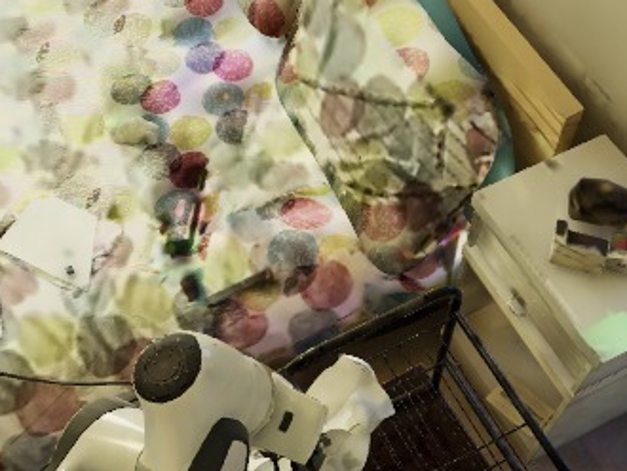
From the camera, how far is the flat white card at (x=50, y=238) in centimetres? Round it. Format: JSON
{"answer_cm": 221}
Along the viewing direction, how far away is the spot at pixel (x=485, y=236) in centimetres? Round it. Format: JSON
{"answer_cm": 200}
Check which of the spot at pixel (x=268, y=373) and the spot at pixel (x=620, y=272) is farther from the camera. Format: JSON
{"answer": "spot at pixel (x=620, y=272)"}
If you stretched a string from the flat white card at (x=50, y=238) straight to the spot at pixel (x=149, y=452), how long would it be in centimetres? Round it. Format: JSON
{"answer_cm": 155}
